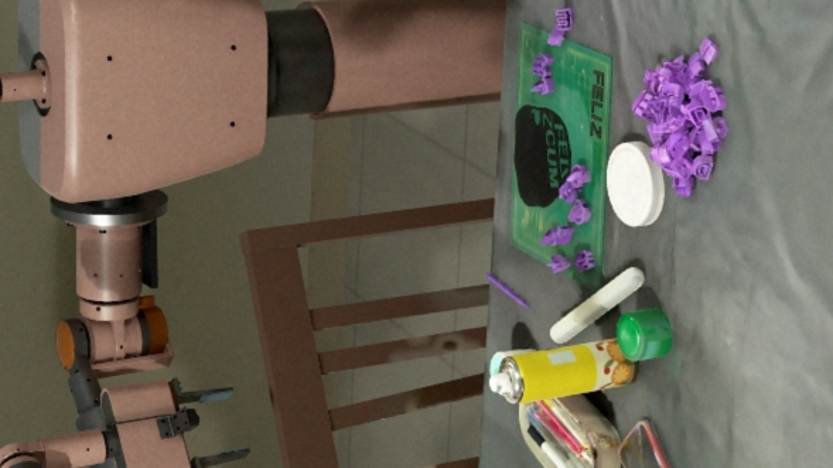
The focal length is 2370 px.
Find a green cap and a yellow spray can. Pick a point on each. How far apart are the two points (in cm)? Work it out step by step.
Green cap: pixel (648, 325), depth ≈ 278.9 cm
Yellow spray can: pixel (601, 371), depth ≈ 283.5 cm
Gap in the image plane ≈ 8.0 cm
Depth gap = 283.5 - 278.9 = 4.6 cm
Total distance = sqrt(gap in the image plane^2 + depth gap^2) = sqrt(8.0^2 + 4.6^2) = 9.2 cm
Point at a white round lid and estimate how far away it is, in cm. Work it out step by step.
Position in the image: (635, 200)
Edge pixels: (635, 141), (635, 226)
Size in pixels = 226 - 141 = 85 px
Actual size ≈ 10.1 cm
Depth = focal length * actual size / size in pixels = 2370 * 10.1 / 85 = 281.6 cm
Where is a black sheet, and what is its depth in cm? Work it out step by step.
Position in the image: (533, 133)
Edge pixels: (542, 107), (542, 207)
Size in pixels = 207 - 107 = 100 px
Actual size ≈ 13.0 cm
Depth = focal length * actual size / size in pixels = 2370 * 13.0 / 100 = 308.1 cm
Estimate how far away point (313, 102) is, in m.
3.447
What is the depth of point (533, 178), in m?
3.045
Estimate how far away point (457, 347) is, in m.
3.323
